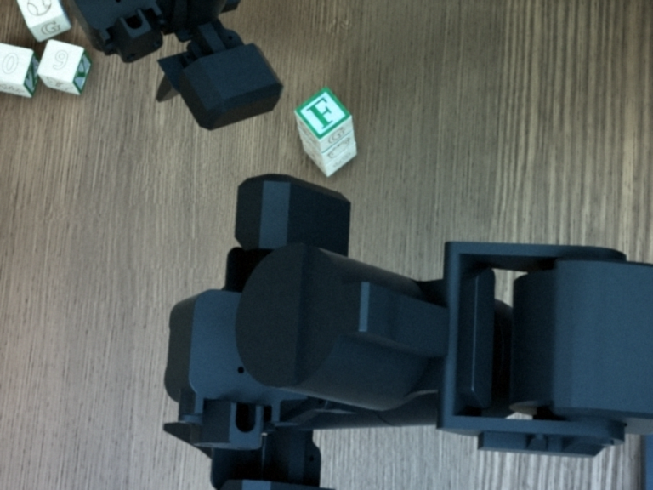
Depth ordering question: the surface at x=247, y=350 in front of the surface at x=482, y=207 relative to the camera? Return JSON.
=> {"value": true}
Which is at a greater distance from the camera, the surface at x=585, y=214 or the surface at x=185, y=410? Return JSON.
=> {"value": "surface at x=585, y=214"}
From this vantage point, how far off is the cube at x=323, y=129? Answer in centimeters. Return JSON.
=> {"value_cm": 97.7}
Estimate the distance that separates the surface at x=185, y=410 and the surface at x=585, y=214. Answer in centimeters. Return JSON.
=> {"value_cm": 52.9}
Need depth of the surface at x=569, y=54 from the camera. Answer in centimeters. Return JSON.
=> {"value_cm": 108.0}
Distance of the surface at x=125, y=126 from the lens? Answer in centimeters. Return JSON.
=> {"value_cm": 108.8}
Where along the depth axis is the surface at x=479, y=11, counting from the camera? Answer in centimeters. Return JSON.
=> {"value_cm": 109.4}
How far from the surface at x=247, y=350 is the cube at x=323, y=129? Answer in centimeters. Return JSON.
=> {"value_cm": 45.3}
